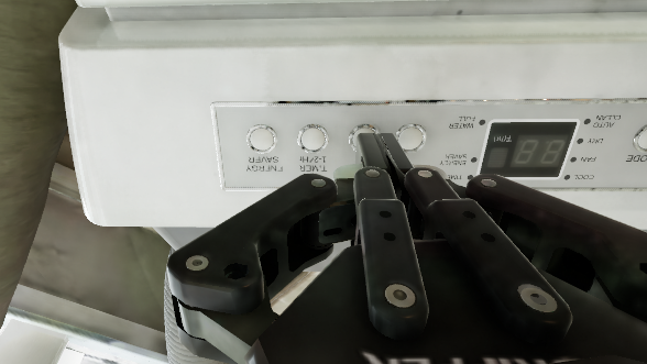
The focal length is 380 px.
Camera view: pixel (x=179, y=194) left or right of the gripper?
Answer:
Left.
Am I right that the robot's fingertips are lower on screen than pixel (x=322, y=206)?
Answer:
No.
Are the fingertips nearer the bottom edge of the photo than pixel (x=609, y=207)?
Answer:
No.
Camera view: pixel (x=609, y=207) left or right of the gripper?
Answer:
Right.
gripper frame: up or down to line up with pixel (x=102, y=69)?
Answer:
It's up.
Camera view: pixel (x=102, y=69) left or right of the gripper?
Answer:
Left.
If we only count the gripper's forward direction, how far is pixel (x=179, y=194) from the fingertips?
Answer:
2.5 cm more.
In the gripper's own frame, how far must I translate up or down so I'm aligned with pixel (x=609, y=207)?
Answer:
Shift 3.9 cm down.
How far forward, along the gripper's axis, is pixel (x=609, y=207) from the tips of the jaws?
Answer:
Around 1.9 cm to go.
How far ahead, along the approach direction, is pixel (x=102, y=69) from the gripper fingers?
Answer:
Still 2.5 cm.
